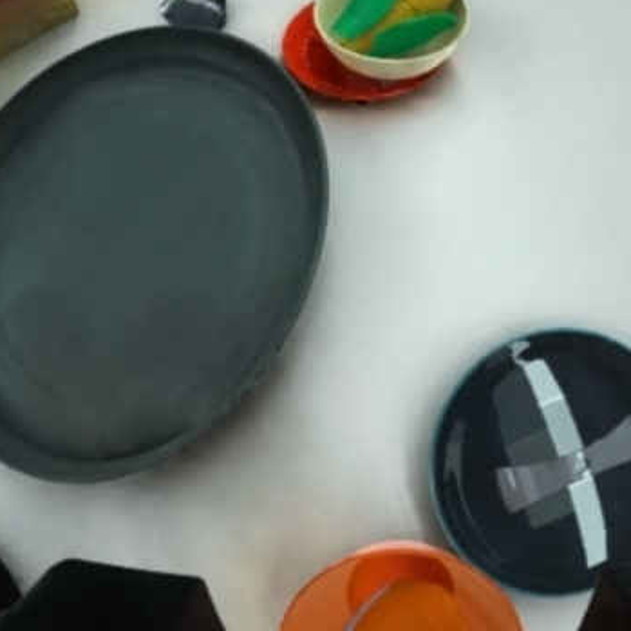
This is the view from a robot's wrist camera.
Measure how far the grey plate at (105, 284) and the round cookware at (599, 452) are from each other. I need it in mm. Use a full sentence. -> The distance from the grey plate at (105, 284) to the round cookware at (599, 452) is 245mm.
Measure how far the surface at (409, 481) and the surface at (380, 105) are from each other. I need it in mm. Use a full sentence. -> The distance from the surface at (409, 481) to the surface at (380, 105) is 196mm.
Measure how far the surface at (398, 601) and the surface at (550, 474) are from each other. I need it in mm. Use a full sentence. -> The distance from the surface at (398, 601) to the surface at (550, 474) is 83mm.
